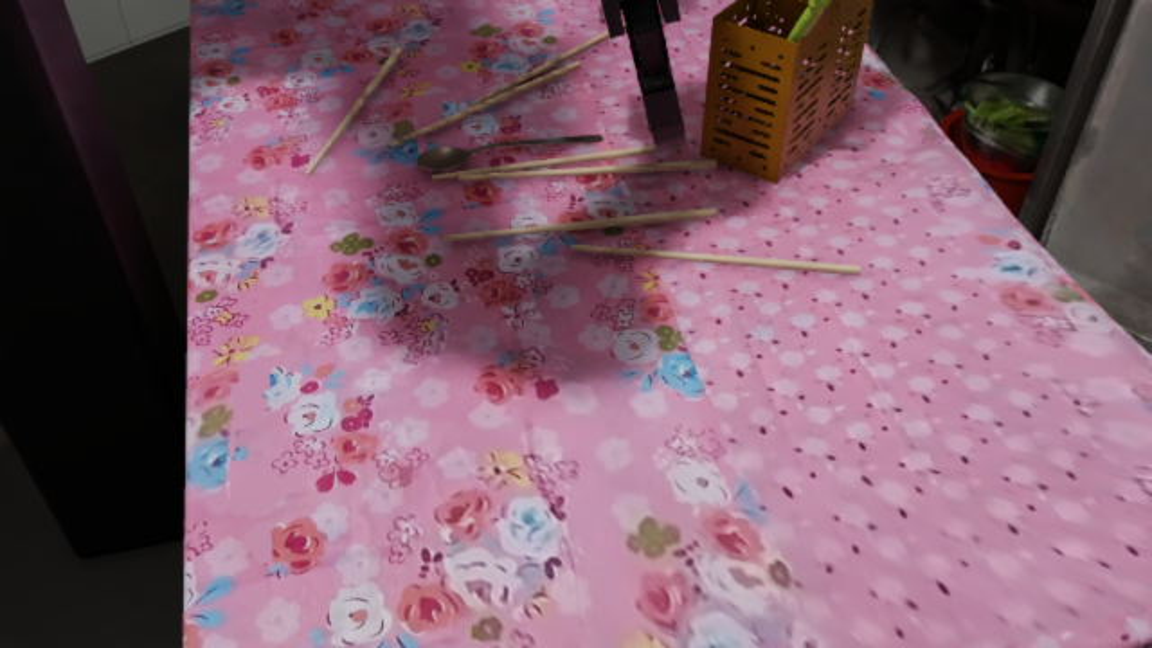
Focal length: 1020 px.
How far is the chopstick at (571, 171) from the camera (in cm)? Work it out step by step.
Actual size ≈ 22.3 cm
Opposite edges: (457, 178), (715, 163)
Apparent size = √((715 - 457)² + (178 - 163)²) = 258 px
Distance from the camera = focal length × actual size / apparent size = 1020 × 22.3 / 258 = 88.2 cm
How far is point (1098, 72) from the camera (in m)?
1.56
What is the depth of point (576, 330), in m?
0.74
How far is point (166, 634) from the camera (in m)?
1.09
